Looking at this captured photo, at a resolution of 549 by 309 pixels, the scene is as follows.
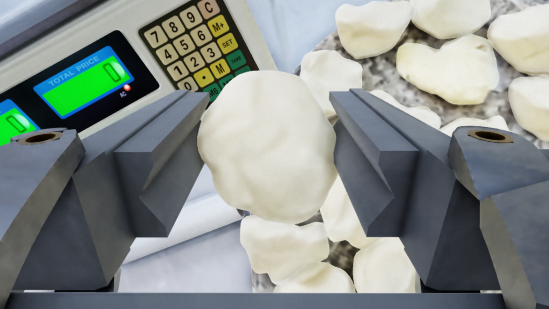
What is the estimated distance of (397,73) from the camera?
224 mm

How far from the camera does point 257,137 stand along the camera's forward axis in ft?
0.286

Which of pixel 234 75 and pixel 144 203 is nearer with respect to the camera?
pixel 144 203

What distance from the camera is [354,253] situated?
198mm

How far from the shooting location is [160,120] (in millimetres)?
74

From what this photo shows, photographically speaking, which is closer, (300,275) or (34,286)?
(34,286)

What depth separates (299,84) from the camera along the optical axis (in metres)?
0.102

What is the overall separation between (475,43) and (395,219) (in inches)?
8.47

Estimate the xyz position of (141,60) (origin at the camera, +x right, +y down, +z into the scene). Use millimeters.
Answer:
(-96, -68, 205)

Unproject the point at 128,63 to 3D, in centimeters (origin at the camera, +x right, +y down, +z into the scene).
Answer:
(-10.6, -6.6, 20.4)

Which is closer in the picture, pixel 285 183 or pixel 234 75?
pixel 285 183

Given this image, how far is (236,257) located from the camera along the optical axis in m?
0.227

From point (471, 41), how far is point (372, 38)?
0.246 feet

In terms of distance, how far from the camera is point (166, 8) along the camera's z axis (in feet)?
0.638

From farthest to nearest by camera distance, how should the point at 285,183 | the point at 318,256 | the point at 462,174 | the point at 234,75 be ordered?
the point at 234,75 → the point at 318,256 → the point at 285,183 → the point at 462,174

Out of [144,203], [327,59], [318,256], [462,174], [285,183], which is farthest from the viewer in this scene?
[327,59]

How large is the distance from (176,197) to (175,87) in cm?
16.8

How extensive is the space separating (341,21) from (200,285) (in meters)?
0.227

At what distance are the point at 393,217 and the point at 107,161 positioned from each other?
5.9 cm

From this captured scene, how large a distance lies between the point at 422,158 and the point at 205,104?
7.2 centimetres

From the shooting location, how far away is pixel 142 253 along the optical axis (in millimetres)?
218

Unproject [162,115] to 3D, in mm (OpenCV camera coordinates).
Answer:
(-31, -11, 79)

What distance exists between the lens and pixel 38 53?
0.624ft
